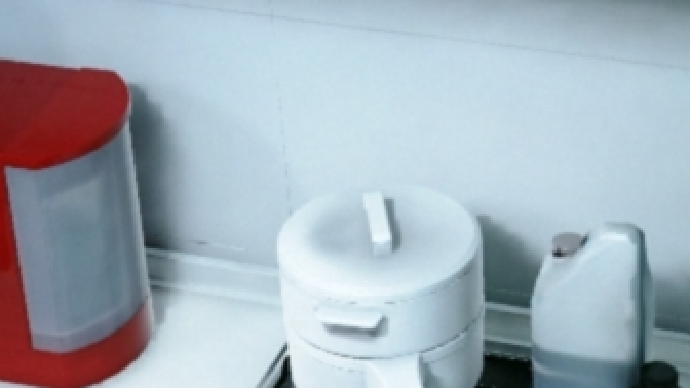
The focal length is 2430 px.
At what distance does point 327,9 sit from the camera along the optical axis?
7.862ft

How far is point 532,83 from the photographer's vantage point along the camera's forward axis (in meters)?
2.353

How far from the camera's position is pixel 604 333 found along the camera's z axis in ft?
7.343

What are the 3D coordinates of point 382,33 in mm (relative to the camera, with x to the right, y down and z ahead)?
(37, -157, 2387)

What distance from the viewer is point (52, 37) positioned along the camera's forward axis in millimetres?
2542

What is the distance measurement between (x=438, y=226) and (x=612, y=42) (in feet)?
0.789

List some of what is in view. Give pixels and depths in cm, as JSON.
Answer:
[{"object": "white pot", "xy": [348, 370], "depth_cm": 227.1}, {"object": "container", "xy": [602, 306], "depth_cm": 222.6}]

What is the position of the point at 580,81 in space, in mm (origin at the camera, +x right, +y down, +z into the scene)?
(226, -108, 2332)

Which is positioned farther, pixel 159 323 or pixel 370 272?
pixel 159 323

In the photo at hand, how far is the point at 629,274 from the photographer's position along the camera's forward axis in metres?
2.218

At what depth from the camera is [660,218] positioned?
7.810ft

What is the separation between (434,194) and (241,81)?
258mm

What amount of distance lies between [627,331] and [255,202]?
1.623 feet

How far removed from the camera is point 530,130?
2383 mm

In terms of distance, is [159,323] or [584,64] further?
[159,323]

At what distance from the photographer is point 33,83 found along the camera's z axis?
2460 mm

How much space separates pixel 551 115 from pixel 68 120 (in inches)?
18.54

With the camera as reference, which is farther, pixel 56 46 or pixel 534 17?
pixel 56 46
